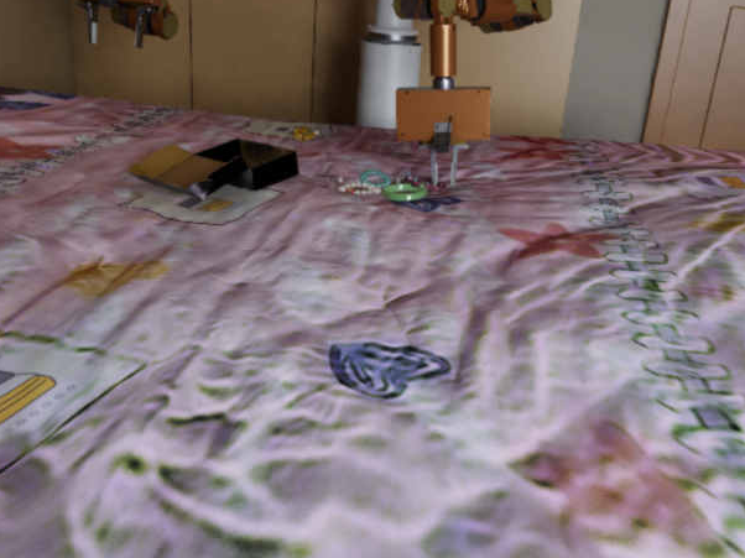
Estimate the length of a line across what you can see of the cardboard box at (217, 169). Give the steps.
True size ~ 26.2 cm
Edges: (137, 177), (298, 162)
Apparent size = sqrt((298 - 137)**2 + (177 - 162)**2) = 162 px
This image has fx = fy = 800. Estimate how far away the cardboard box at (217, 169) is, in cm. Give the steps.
Depth = focal length * true size / apparent size = 800 * 26.2 / 162 = 129.4 cm
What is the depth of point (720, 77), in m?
2.823
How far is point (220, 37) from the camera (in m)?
2.513
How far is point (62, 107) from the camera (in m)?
1.746
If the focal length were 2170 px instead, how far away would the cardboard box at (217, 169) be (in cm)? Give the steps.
Depth = focal length * true size / apparent size = 2170 * 26.2 / 162 = 351.0 cm
